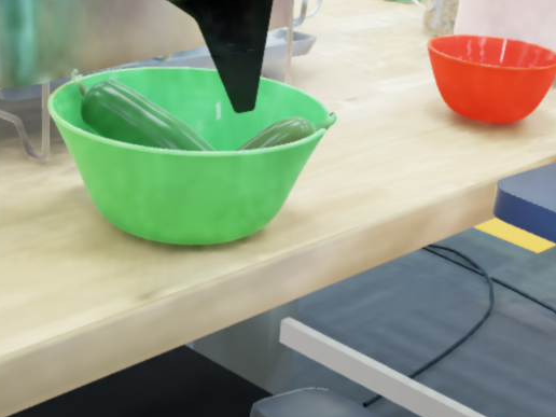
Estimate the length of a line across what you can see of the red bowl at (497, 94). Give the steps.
Actual size ≈ 9.3 cm
Opposite edges: (433, 74), (552, 83)
Size in pixels = √((552 - 433)² + (83 - 74)²) = 119 px
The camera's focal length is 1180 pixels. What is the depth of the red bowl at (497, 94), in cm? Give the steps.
Distance = focal length · actual size / size in pixels = 1180 · 9.3 / 119 = 92.2 cm
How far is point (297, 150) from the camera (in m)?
0.642
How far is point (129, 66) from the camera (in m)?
0.815
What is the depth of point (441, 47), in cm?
96.7
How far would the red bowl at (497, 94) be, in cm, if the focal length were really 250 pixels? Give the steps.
Distance = focal length · actual size / size in pixels = 250 · 9.3 / 119 = 19.5 cm
